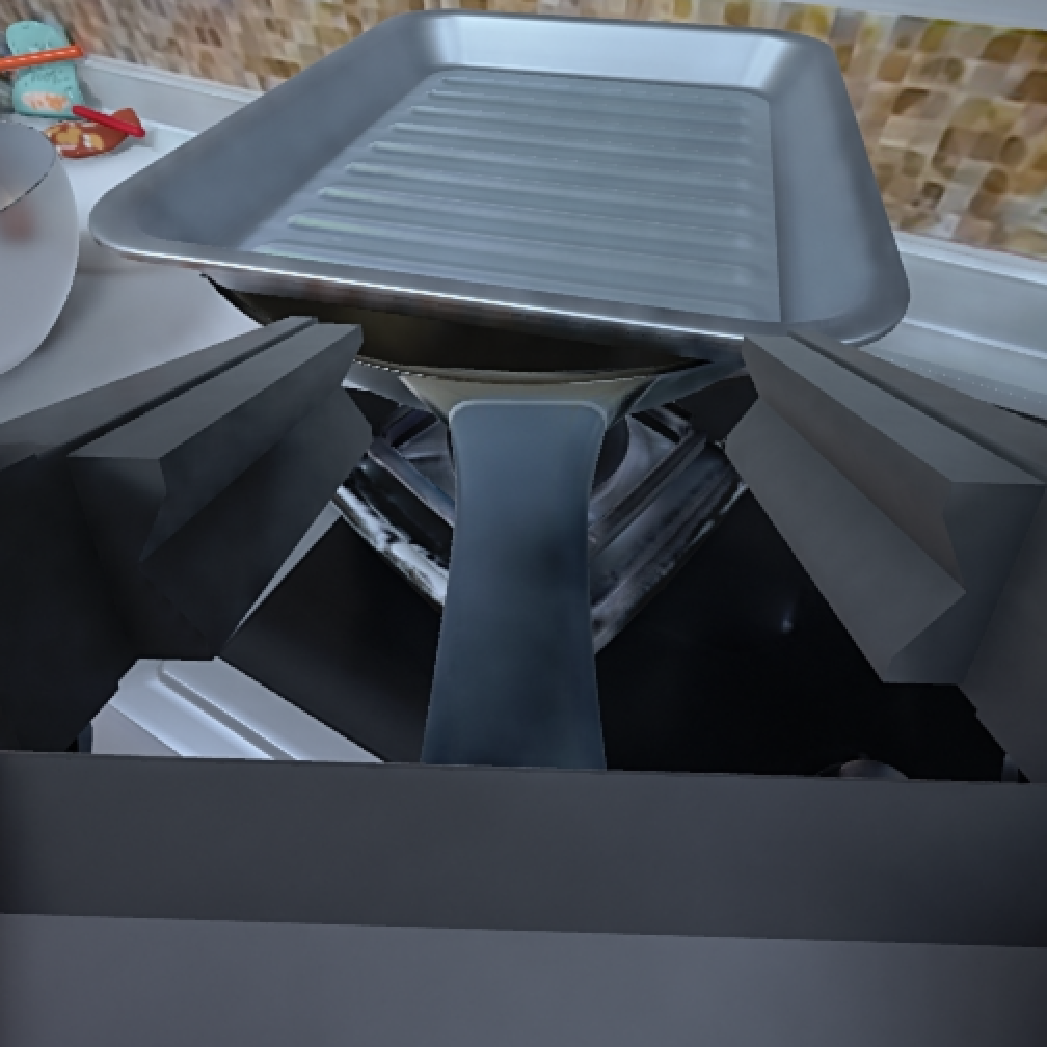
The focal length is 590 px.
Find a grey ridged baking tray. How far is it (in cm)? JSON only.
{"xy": [624, 123], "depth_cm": 35.4}
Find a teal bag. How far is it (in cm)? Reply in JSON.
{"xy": [36, 92], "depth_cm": 80.3}
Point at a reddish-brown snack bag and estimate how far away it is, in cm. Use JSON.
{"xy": [109, 136], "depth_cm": 74.2}
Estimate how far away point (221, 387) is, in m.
0.06
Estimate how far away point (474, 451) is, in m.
0.18
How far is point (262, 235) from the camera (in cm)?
26.4
